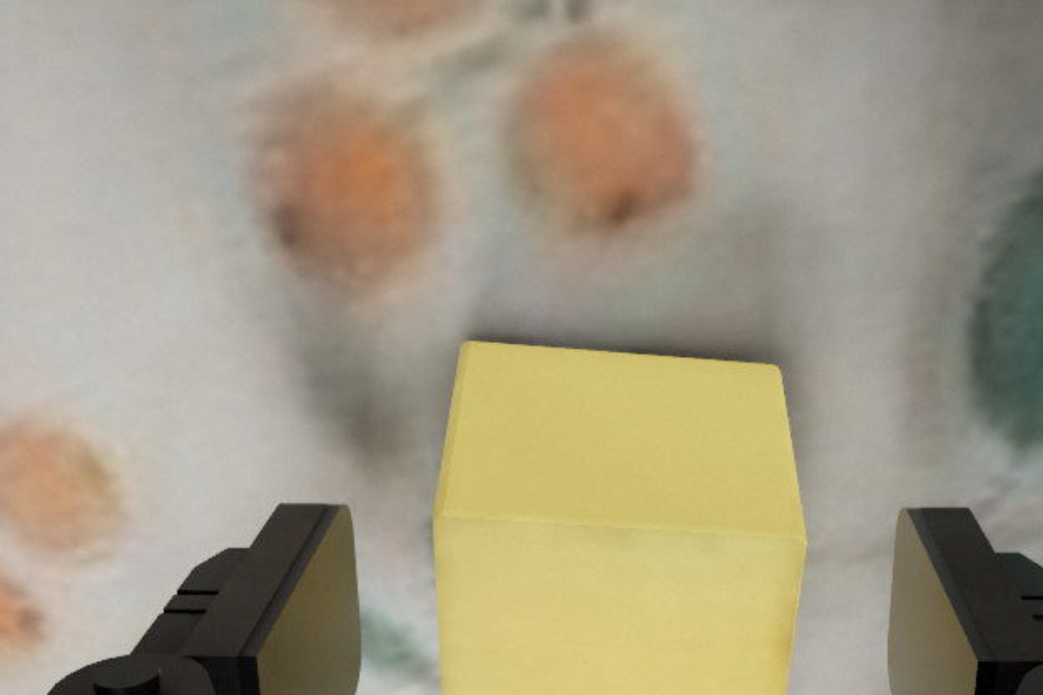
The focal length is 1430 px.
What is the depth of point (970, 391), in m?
0.166
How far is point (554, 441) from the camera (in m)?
0.144
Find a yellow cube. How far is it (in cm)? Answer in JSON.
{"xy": [642, 602], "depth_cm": 13.7}
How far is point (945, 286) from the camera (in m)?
0.159
